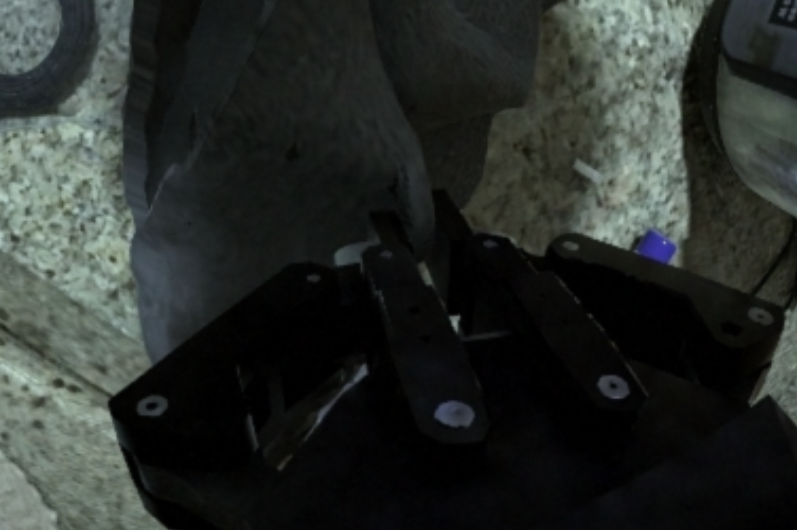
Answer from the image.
The bagged cable located at (22, 22): how do the jaws need to move on all three axes to get there?
208 mm to the left, then 52 mm up, then 212 mm forward.
